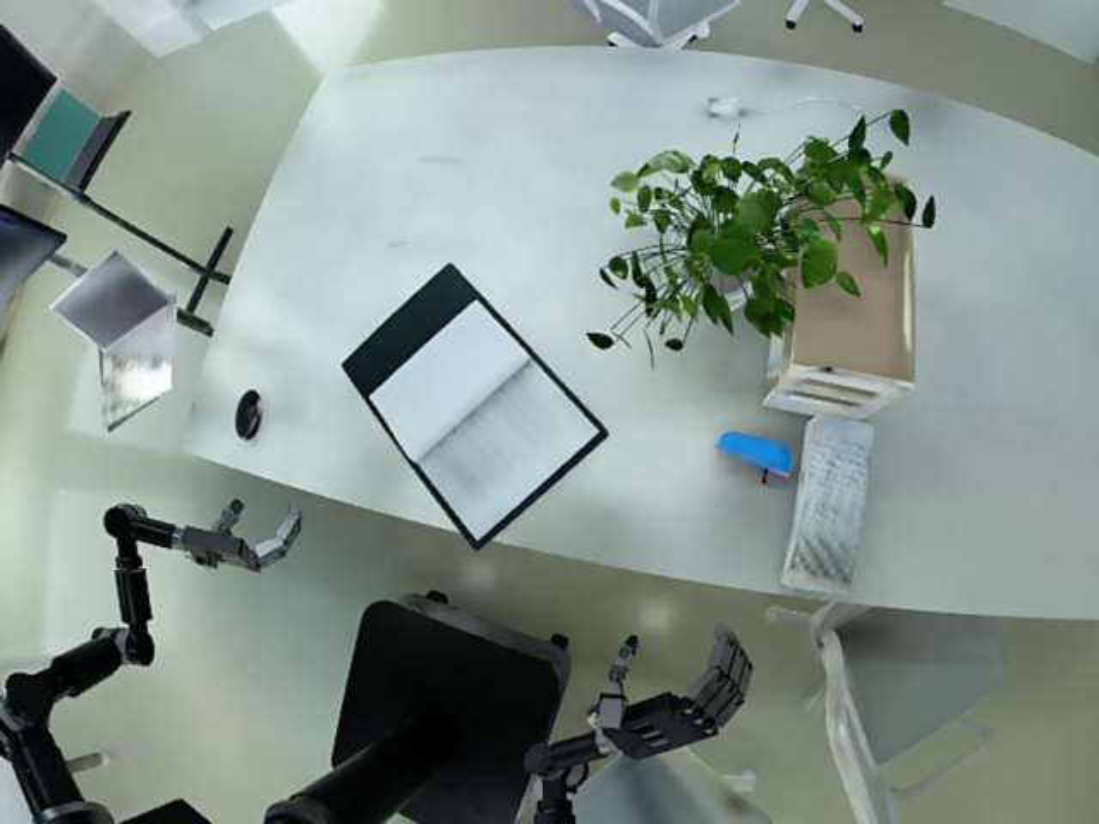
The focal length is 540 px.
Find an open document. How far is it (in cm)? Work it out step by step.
Pixel: (426, 381)
Opposite edges: (406, 459), (530, 347)
Span in the image = √((530 − 406)² + (459 − 347)²) = 167 px
Real span ≈ 31.7 cm
Depth = focal length × real span ÷ span in the image = 540 × 31.7 ÷ 167 = 102.5 cm
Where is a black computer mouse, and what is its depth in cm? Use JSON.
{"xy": [253, 412], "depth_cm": 109.9}
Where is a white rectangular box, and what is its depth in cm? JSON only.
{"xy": [814, 515], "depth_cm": 79.0}
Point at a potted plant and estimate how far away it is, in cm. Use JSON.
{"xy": [732, 256], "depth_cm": 68.3}
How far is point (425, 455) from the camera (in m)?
1.015
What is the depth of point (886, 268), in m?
0.681
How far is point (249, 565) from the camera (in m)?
0.897
